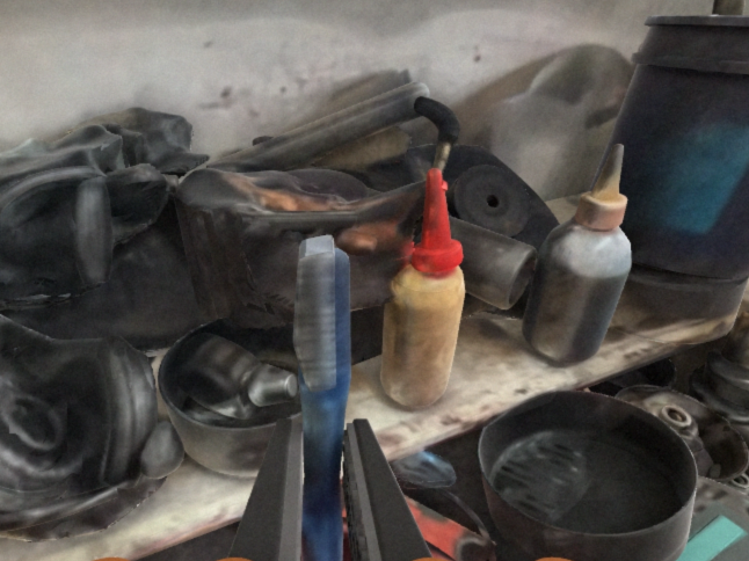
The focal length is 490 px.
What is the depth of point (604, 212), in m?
0.251
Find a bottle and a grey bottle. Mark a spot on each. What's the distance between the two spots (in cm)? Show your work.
Bottle: pixel (417, 376), depth ≈ 25.7 cm
Grey bottle: pixel (591, 267), depth ≈ 25.9 cm
Offset in the image plane ≈ 10.9 cm
Depth offset = 25.9 - 25.7 = 0.2 cm
Total distance = √(offset in the image plane² + depth offset²) = √(10.9² + 0.2²) = 10.9 cm
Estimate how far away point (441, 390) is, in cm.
27.0
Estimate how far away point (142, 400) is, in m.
0.208
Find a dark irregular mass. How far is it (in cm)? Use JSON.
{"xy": [5, 234], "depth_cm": 24.2}
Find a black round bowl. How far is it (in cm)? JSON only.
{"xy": [606, 472], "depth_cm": 27.4}
